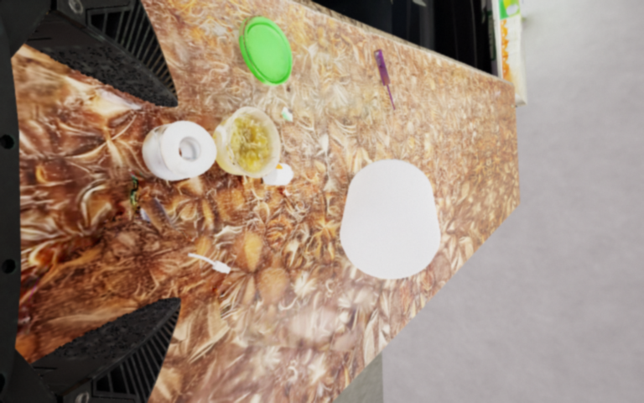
Q1. Could you estimate how far the white round lamp at (x=391, y=210) is from the camera, in centimetres? Just the number.
A1. 40.6

Q2. Can you tell how far the white spool at (x=189, y=166) is from the camera, in centimetres? Just the number.
A2. 30.7

Q3. distance from camera to the purple screwdriver at (x=381, y=62), in centimetres? Just the number.
A3. 61.6

